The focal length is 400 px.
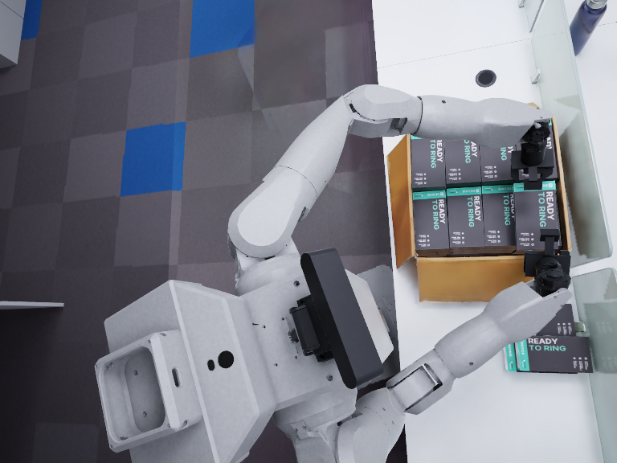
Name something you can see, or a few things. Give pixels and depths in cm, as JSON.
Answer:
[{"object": "frosted glass divider", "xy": [533, 7], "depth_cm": 143.1}, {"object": "box", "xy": [427, 223], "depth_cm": 131.1}, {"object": "blue bottle", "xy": [586, 20], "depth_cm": 127.3}]

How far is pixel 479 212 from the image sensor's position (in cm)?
127.4

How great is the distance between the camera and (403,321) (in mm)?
1431

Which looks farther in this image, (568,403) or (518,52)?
(518,52)

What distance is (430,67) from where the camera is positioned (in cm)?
159.4

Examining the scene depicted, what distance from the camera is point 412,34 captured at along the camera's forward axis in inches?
64.72

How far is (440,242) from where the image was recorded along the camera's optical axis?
1.288 metres

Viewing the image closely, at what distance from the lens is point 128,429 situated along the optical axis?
562 millimetres

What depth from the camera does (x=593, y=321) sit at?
3.847 feet

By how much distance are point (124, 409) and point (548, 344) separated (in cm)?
120.5

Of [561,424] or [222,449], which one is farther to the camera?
[561,424]

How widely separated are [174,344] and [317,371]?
20.9 cm

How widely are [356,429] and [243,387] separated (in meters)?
0.245

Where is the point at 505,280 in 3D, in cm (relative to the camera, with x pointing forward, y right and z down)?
(125.2, 62.4, 15.4)

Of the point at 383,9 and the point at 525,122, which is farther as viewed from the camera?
the point at 383,9

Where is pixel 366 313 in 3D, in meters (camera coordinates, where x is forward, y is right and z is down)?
(0.753, 0.111, 0.155)

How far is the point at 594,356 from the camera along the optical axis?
1.189 metres

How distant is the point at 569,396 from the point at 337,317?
3.865ft
